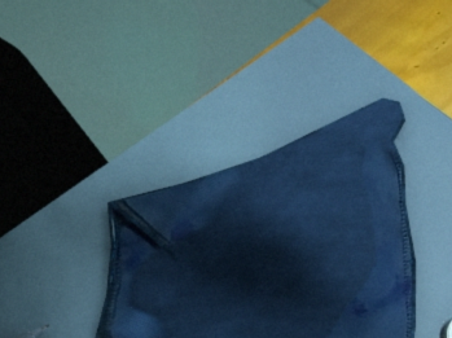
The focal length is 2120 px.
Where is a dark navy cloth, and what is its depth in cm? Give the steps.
Position in the image: (251, 228)
Edges: (110, 250), (410, 234)
Apparent span = sqrt((410 - 110)^2 + (250 - 234)^2) = 300 px
Physical span ≈ 13.4 cm
Distance from the camera = focal length * physical span / apparent span = 2120 * 13.4 / 300 = 94.7 cm
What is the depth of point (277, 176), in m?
0.97
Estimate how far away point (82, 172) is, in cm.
139.6
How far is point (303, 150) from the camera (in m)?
0.98
